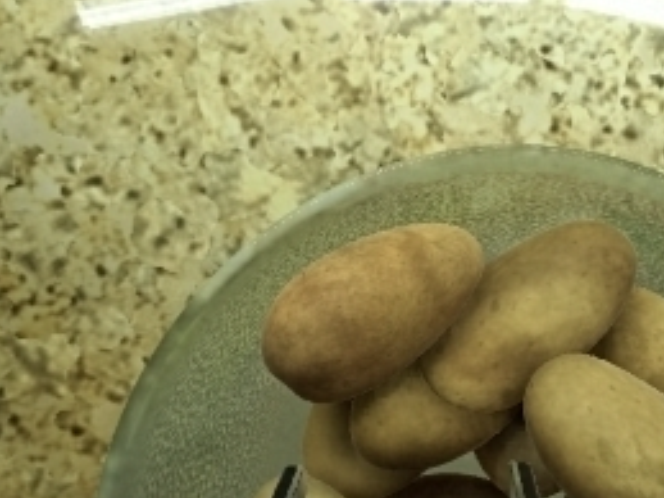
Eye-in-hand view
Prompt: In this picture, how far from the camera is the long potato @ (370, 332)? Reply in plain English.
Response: Approximately 21.5 centimeters.

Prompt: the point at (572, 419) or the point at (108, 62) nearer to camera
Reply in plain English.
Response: The point at (572, 419) is closest.

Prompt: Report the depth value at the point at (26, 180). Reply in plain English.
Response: It's roughly 32.6 centimeters from the lens.

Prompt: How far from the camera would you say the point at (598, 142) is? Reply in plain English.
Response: Its depth is about 30.3 centimeters.

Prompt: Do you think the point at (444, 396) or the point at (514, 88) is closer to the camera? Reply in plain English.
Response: The point at (444, 396).

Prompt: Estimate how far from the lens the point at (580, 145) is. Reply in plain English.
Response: Somewhere near 30.4 centimeters.

